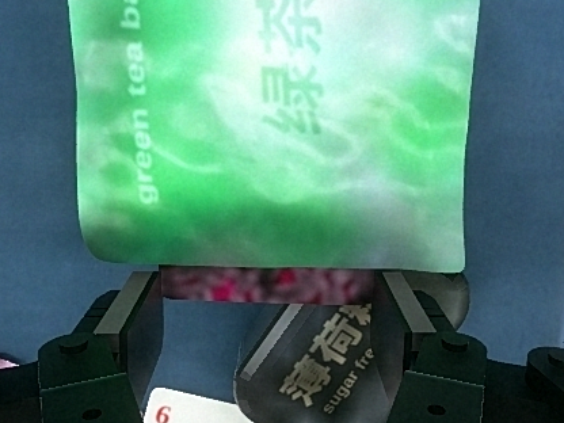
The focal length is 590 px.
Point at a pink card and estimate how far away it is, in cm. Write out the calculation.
Pixel: (176, 288)
Opposite edges: (161, 283), (374, 286)
Size in pixels = sqrt((374 - 161)**2 + (286 - 283)**2) = 213 px
Physical size ~ 5.5 cm
Distance from the camera = focal length * physical size / size in pixels = 590 * 5.5 / 213 = 15.2 cm
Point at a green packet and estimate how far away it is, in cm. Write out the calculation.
Pixel: (346, 157)
Opposite edges: (75, 79), (470, 95)
Size in pixels = sqrt((470 - 75)**2 + (95 - 79)**2) = 395 px
Physical size ~ 9.4 cm
Distance from the camera = focal length * physical size / size in pixels = 590 * 9.4 / 395 = 14.0 cm
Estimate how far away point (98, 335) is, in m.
0.111
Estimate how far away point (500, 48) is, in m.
0.184
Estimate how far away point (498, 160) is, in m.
0.191
